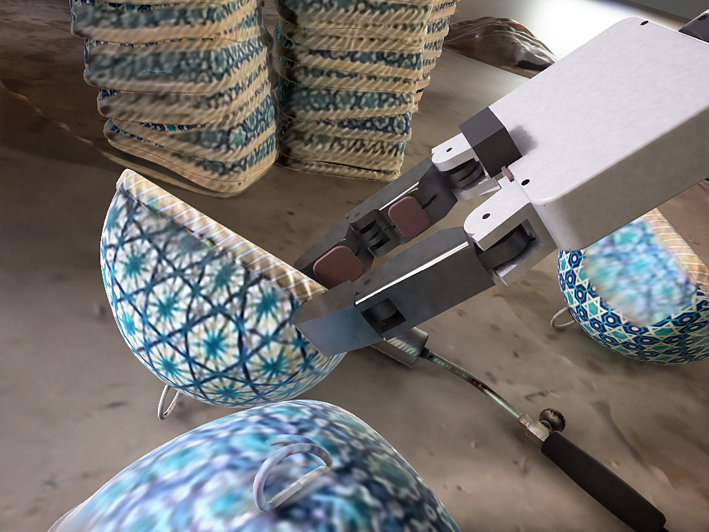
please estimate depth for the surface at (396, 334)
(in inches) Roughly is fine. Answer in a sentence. It's 15 inches away.
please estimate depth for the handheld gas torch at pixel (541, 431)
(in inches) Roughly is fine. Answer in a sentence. It's 24 inches away.
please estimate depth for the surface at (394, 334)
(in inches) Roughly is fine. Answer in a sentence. It's 15 inches away.
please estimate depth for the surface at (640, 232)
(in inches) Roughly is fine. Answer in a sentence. It's 27 inches away.
